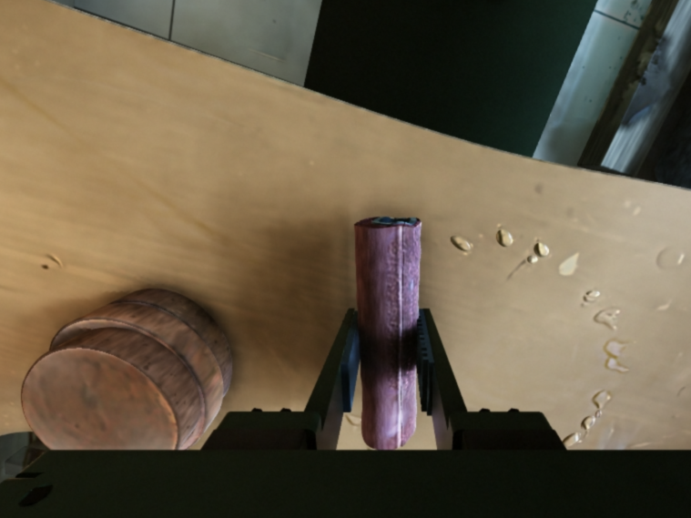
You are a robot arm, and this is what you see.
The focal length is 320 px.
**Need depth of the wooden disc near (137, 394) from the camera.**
158 millimeters

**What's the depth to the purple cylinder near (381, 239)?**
128 millimeters

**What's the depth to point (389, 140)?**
159 millimeters

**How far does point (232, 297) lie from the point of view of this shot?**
197 millimeters

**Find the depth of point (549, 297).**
168 millimeters

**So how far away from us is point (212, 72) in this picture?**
164 millimeters

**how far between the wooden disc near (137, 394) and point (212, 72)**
152 millimeters

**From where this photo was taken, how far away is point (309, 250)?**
182 millimeters

